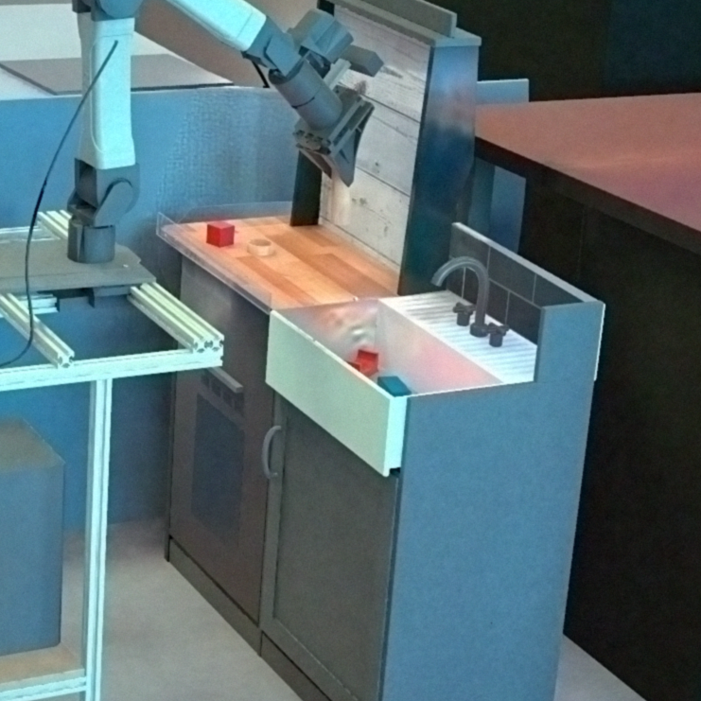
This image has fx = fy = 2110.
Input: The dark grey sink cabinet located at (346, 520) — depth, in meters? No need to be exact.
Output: 2.8 meters
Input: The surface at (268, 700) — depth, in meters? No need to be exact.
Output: 2.9 meters
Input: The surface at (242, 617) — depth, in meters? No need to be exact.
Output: 3.1 meters
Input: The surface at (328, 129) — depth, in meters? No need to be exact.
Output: 2.9 meters
